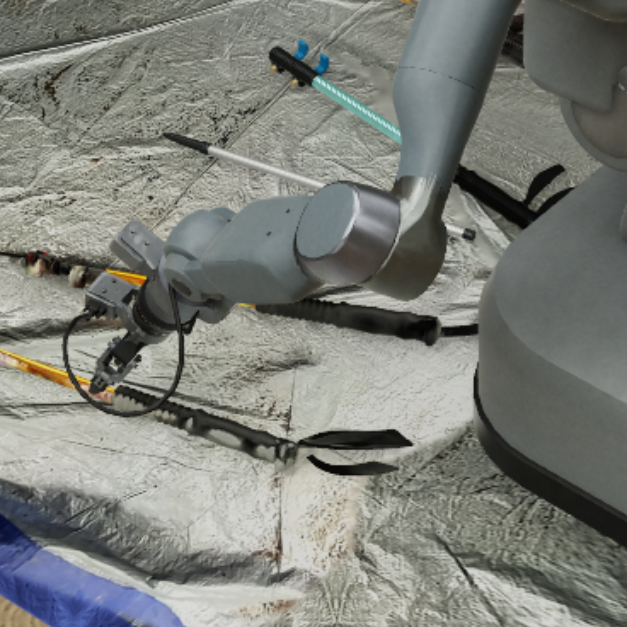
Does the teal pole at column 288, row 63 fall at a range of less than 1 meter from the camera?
No

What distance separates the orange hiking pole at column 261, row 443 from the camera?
~2.67 meters

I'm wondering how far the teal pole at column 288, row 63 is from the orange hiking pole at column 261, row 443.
~0.73 meters

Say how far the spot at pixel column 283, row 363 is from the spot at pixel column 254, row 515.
~0.25 meters

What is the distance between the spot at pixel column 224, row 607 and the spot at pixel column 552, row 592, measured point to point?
~0.35 meters

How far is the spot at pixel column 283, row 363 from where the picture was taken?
~2.80 meters

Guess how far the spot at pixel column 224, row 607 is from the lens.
~2.53 meters

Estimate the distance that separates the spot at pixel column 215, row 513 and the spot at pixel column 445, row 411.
~0.31 meters

